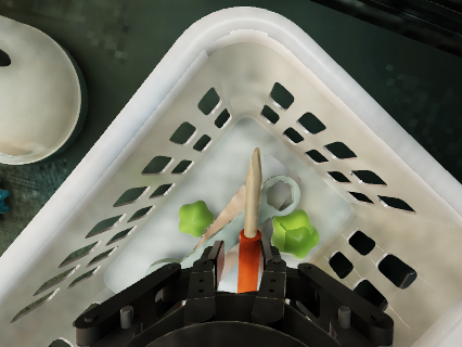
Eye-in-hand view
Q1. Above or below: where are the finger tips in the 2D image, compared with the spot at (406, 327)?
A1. above

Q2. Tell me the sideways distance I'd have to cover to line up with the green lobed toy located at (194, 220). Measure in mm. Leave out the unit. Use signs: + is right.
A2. -41

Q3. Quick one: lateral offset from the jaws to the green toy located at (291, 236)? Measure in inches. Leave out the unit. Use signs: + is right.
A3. +1.6

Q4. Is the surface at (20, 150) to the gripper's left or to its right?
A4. left

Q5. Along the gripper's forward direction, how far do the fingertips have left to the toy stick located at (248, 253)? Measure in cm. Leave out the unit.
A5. 0.7

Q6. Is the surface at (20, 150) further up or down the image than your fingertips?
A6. up

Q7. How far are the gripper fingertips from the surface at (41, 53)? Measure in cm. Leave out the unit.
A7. 22.3

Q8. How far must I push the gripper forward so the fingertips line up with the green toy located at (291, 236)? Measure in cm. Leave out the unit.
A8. 1.2

